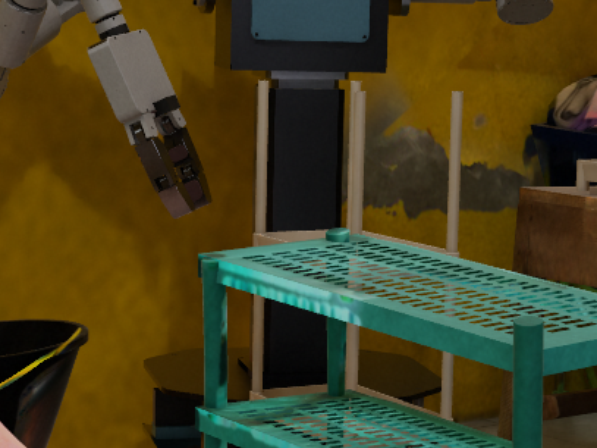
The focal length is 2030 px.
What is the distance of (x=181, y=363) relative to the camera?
12.472 ft

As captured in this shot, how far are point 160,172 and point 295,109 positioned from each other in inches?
22.23

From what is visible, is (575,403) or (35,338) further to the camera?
(575,403)

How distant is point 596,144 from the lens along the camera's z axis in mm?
4332

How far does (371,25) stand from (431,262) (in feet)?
4.06

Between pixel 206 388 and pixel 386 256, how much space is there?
26.4 centimetres

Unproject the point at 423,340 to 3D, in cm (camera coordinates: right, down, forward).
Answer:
(12.9, 12.0, 210.2)

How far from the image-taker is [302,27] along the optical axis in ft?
11.79

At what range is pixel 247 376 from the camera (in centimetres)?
368.5

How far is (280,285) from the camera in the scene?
2269mm

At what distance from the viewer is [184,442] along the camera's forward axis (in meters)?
3.68

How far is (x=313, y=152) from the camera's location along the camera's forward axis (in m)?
3.64

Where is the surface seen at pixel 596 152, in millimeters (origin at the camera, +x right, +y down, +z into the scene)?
(636, -154, 4339)

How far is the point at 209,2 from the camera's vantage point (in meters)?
3.58

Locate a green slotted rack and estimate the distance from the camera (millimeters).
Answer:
(527, 348), 1954 millimeters

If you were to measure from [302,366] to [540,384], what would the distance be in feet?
5.66
